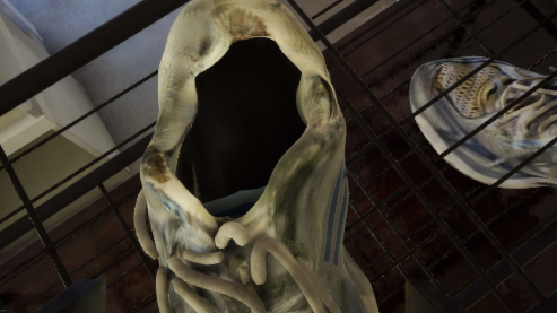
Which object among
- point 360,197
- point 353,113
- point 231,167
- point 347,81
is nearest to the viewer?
point 231,167

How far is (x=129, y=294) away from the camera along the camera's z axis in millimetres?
571

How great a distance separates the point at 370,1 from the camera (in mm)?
494

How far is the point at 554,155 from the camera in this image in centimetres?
36.8

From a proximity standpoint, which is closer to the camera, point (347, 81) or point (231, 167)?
point (231, 167)

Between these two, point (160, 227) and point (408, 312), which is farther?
point (160, 227)

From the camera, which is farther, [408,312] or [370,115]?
[370,115]

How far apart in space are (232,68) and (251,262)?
4.67 inches

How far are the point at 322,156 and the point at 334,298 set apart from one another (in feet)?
0.210

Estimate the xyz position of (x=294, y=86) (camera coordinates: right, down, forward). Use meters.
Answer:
(0.008, -0.037, 0.246)

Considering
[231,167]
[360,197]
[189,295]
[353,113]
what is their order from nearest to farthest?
[189,295], [231,167], [353,113], [360,197]

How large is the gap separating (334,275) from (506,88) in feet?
0.928

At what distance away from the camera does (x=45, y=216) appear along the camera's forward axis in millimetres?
452

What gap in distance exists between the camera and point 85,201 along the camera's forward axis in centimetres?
141.1

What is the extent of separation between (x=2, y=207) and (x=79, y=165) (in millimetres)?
243

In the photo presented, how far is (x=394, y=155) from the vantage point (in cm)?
59.8

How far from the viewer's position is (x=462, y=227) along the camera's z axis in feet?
1.867

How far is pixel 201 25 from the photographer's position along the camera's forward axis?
19.5cm

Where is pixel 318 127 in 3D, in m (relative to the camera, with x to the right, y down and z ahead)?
(0.015, -0.011, 0.184)

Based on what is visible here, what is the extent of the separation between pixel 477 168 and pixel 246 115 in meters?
0.265

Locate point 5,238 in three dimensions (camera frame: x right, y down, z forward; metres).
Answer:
(-0.257, 0.077, 0.446)

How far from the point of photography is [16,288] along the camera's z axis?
581mm
